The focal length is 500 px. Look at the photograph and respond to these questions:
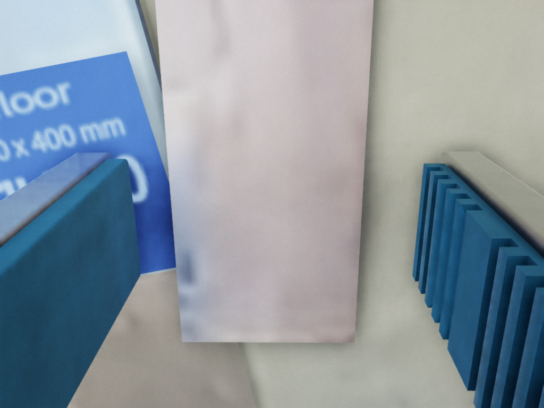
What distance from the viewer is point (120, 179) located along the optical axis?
0.077 metres

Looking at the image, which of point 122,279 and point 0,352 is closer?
point 0,352

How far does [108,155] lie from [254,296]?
35mm

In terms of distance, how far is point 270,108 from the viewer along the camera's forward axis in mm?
79

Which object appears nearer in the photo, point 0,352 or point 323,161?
point 0,352

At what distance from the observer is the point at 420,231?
8.1cm

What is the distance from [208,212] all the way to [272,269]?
0.050 ft

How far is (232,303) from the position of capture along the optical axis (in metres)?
0.091

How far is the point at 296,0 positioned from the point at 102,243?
45 mm

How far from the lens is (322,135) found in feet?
0.263

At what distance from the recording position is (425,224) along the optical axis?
0.078 meters

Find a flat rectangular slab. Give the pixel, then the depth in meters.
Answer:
[237,133], 0.080 meters

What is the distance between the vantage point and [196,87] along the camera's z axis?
0.078 meters

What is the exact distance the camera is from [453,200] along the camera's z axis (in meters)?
0.066

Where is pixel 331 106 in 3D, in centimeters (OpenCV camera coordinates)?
(0.9, -1.5, 7.9)

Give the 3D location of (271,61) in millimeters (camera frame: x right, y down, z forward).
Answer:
(0, -22, 76)
